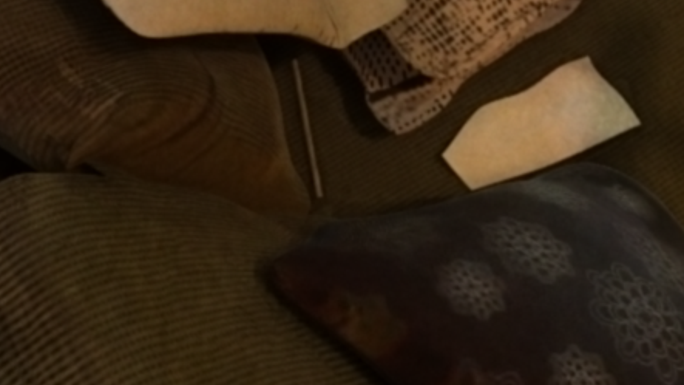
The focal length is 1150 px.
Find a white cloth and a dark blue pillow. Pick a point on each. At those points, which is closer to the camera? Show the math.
White cloth: pixel (530, 118), depth ≈ 116.1 cm
Dark blue pillow: pixel (621, 350), depth ≈ 81.1 cm
Comparison: 81.1 < 116.1
Answer: dark blue pillow
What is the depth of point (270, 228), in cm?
93.2
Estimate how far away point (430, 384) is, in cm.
76.6
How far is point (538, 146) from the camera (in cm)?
114.9
